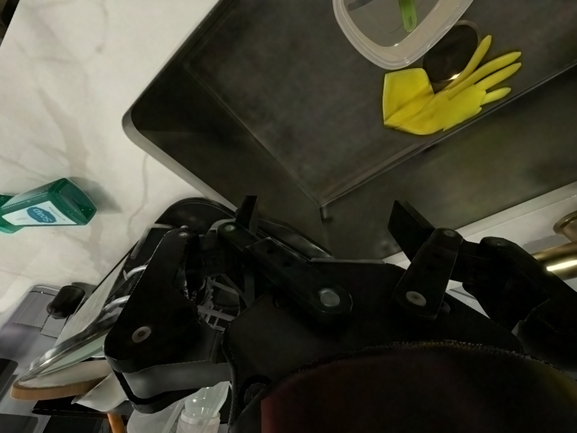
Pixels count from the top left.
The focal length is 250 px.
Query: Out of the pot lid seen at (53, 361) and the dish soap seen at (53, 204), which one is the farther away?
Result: The dish soap
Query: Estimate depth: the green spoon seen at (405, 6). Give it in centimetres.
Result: 34.4 cm
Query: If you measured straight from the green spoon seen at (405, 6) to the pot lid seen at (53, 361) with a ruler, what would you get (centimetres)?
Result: 57.0 cm
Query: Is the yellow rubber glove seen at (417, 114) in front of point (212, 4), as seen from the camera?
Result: No
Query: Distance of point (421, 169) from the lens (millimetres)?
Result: 497 mm
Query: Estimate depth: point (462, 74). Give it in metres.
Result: 0.414 m
